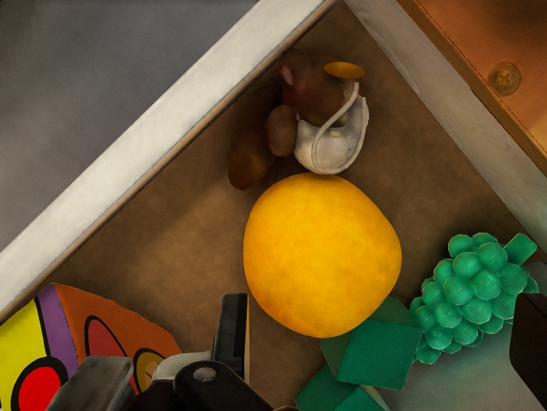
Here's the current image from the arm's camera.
I want the one farther from the camera, the green grapes at (481, 281) or the brown toy at (330, 86).
the green grapes
the depth at the spot at (385, 332)? I need it in millimeters.
240 millimetres
Tell me the distance from the viewpoint to the yellow toy ball at (327, 221). I need it in millimeters.
198 millimetres
What distance is the spot at (399, 215) from the camera at? I need it in millimeters.
260 millimetres
What is the distance between the camera and the spot at (477, 250)? I need it in millimeters.
240 millimetres
How far is the spot at (249, 115) from me, looking through this camera? I need it in millimeters.
214 millimetres
Tell me the distance from the viewpoint to the spot at (217, 176). I need it in millimeters.
241 millimetres
